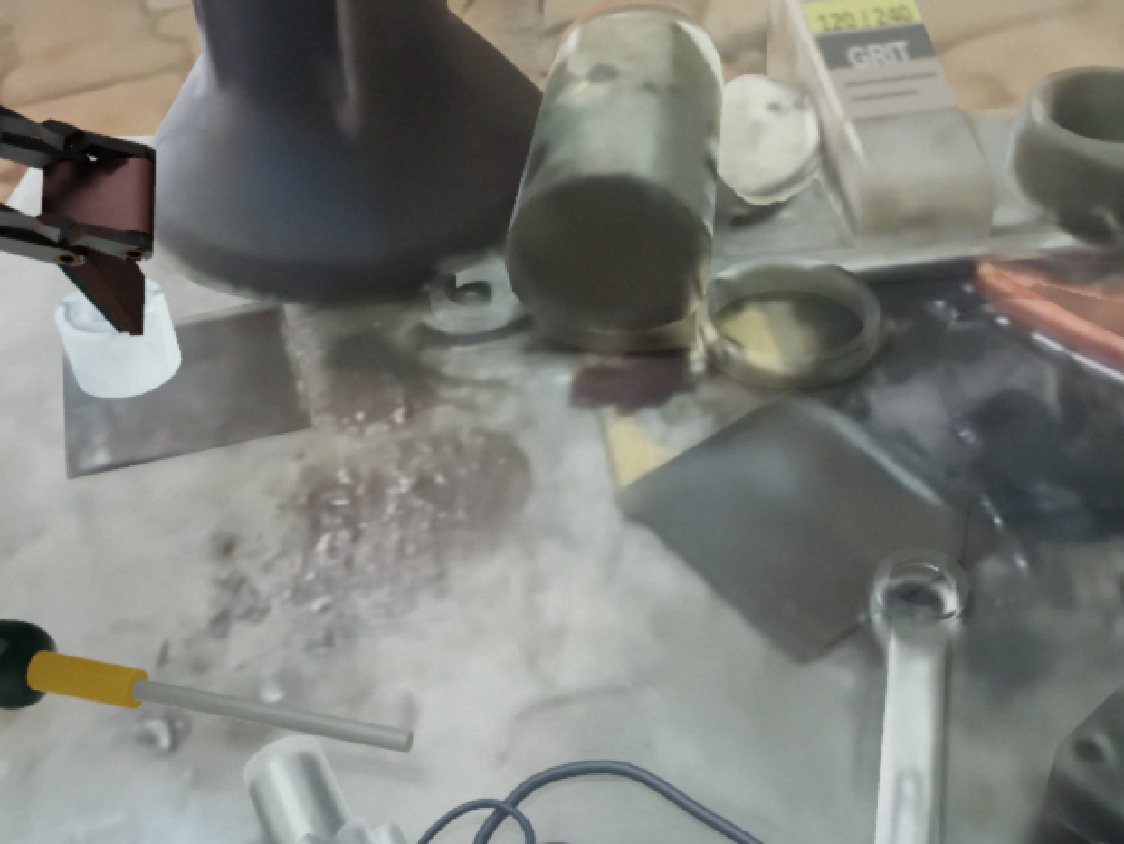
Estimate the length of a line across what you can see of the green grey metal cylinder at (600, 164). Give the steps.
True size ≈ 6.9 cm
Edges: (526, 159), (716, 173)
Size in pixels = sqrt((716 - 526)^2 + (173 - 159)^2) = 191 px
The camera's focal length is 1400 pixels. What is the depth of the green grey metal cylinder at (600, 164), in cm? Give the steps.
Distance from the camera = focal length * true size / size in pixels = 1400 * 6.9 / 191 = 50.6 cm
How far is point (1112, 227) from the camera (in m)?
0.55
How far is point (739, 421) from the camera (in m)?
0.47
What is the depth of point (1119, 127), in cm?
59.2
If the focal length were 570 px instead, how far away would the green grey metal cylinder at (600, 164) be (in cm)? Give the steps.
Distance from the camera = focal length * true size / size in pixels = 570 * 6.9 / 191 = 20.6 cm
